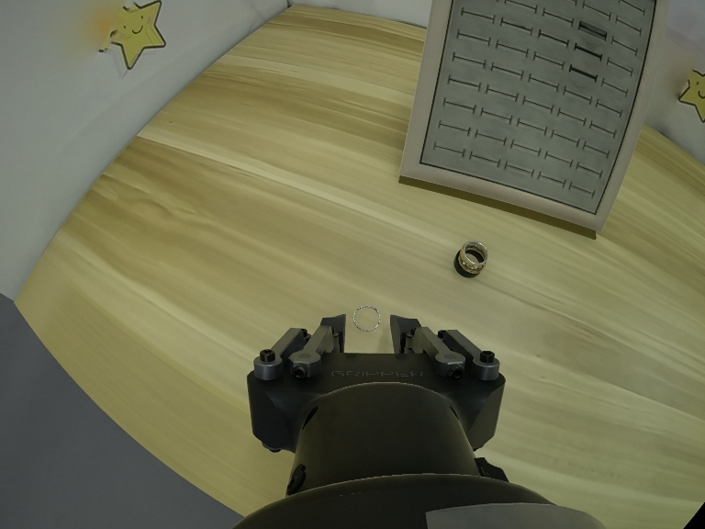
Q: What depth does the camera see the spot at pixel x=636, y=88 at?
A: 201 millimeters
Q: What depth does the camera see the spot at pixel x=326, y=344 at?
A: 147 millimeters
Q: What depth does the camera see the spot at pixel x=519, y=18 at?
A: 204 millimeters
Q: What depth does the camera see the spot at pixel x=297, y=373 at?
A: 117 millimeters
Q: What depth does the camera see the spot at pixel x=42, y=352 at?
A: 917 millimeters
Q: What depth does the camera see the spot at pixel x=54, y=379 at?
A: 880 millimeters
